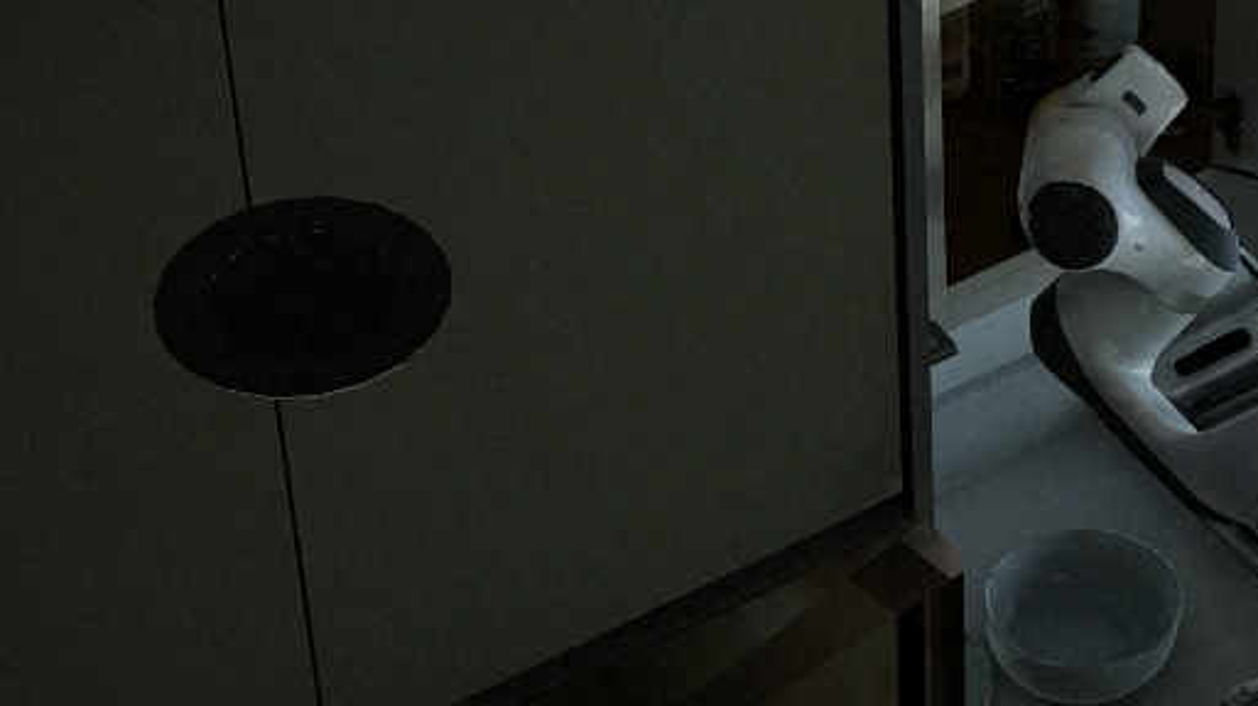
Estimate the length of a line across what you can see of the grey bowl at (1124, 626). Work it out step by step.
Actual size ≈ 17.7 cm
Edge pixels: (985, 615), (1181, 615)
Size in pixels = 1181 − 985 = 196 px
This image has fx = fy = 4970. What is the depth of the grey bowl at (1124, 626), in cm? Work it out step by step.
Distance from the camera = focal length × actual size / size in pixels = 4970 × 17.7 / 196 = 448.8 cm
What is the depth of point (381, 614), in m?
3.190
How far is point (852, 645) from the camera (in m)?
3.328
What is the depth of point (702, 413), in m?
3.256
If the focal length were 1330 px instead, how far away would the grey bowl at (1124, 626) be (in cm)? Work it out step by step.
Distance from the camera = focal length × actual size / size in pixels = 1330 × 17.7 / 196 = 120.1 cm
